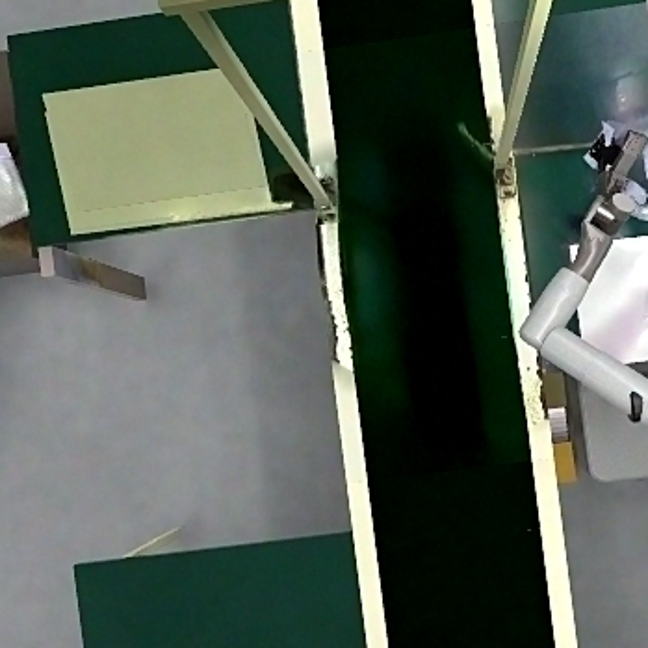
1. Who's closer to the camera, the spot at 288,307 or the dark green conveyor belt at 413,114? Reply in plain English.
Looks like the dark green conveyor belt at 413,114.
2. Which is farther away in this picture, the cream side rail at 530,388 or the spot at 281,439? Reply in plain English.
It would be the spot at 281,439.
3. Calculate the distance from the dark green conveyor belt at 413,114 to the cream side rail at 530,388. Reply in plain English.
Around 82 cm.
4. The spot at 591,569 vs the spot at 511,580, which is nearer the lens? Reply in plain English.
The spot at 511,580 is closer to the camera.
